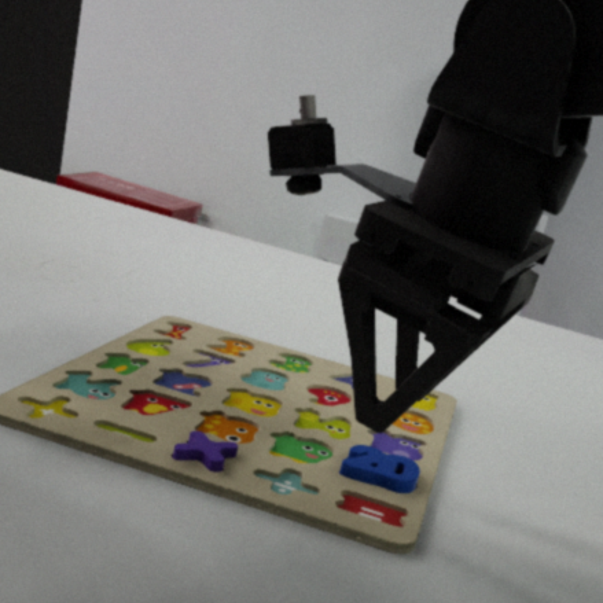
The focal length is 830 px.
Operator: How far apart are the point at [412, 496] and the point at [254, 337] in real space, point to point? (Unit: centimeters)
Robot: Straight line: 25.1 cm.
Operator: How far apart are the point at [539, 153] and the point at [58, 267] in real space, point to point? (Unit: centimeters)
Robot: Straight line: 49.0 cm.
Operator: How far apart are the point at [150, 219] and the point at [113, 437] in real space, point to point? (Unit: centimeters)
Robot: Straight line: 62.8 cm.
Operator: Of the point at [58, 267] and the point at [539, 153], which one is farther from the camera?
Robot: That's the point at [58, 267].
Operator: Depth check: is the point at [254, 337] in front of the point at [412, 496] from the camera's point of view?
Robot: no
Operator: From the camera's point of view, is the point at [113, 437] or the point at [513, 453] farther away?
Robot: The point at [513, 453], I'd say.
Operator: From where this photo was taken, how far away is the point at [150, 219]? (Unit: centimeters)
Robot: That's 101.0 cm.
